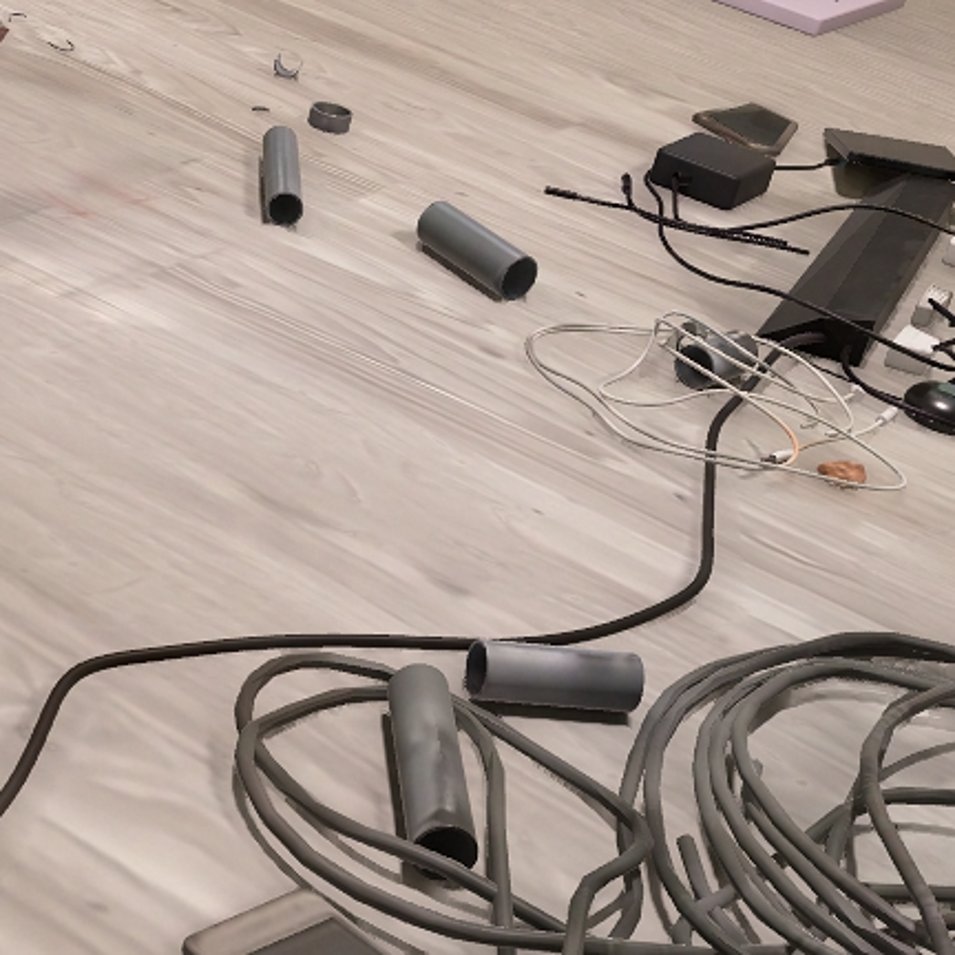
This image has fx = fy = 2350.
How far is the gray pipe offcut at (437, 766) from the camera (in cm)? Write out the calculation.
Actual size ≈ 2.9 cm
Endpoints: (398, 773), (461, 762)
Apparent size = √((461 − 398)² + (773 − 762)²) = 64 px
Distance = focal length × actual size ÷ apparent size = 2350 × 2.9 ÷ 64 = 106.5 cm
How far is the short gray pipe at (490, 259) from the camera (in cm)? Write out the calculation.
Actual size ≈ 9.9 cm
Endpoints: (422, 214), (532, 287)
Apparent size = √((532 − 422)² + (287 − 214)²) = 132 px
Distance = focal length × actual size ÷ apparent size = 2350 × 9.9 ÷ 132 = 176.2 cm
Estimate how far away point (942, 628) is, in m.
1.342
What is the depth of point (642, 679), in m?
1.168
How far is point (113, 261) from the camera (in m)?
1.562
